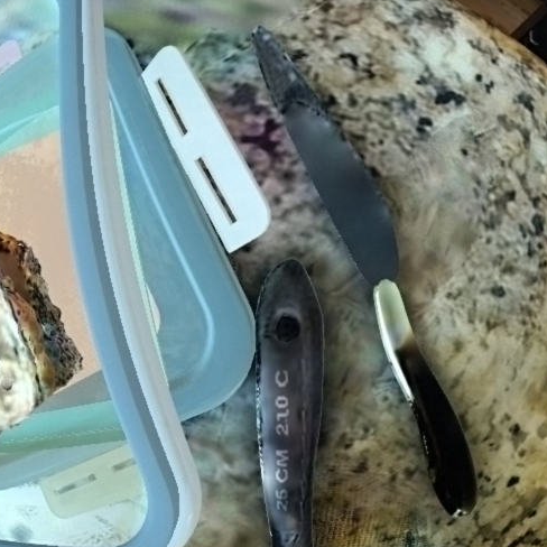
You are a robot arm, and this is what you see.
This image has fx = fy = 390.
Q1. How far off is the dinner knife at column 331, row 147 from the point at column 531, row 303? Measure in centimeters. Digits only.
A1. 10.5

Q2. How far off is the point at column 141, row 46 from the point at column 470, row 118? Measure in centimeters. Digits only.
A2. 13.9

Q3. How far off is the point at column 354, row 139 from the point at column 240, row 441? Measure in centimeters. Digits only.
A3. 12.4

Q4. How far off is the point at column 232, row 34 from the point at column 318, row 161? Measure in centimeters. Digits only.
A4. 6.7

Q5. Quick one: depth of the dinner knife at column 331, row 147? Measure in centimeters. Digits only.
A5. 13.6

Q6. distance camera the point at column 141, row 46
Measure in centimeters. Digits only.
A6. 13.9

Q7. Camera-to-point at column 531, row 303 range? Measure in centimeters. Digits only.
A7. 13.9

